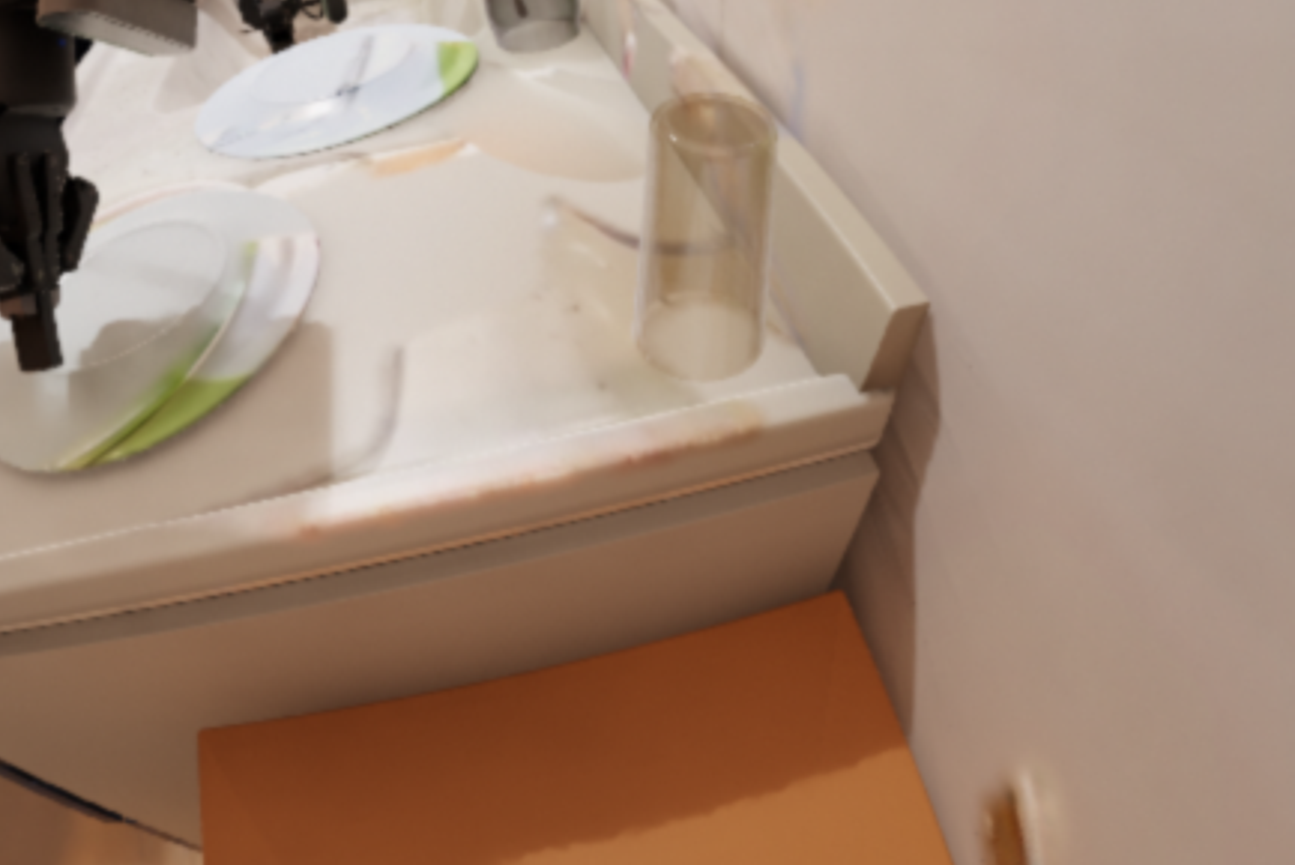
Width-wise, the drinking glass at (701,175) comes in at 54 millimetres.
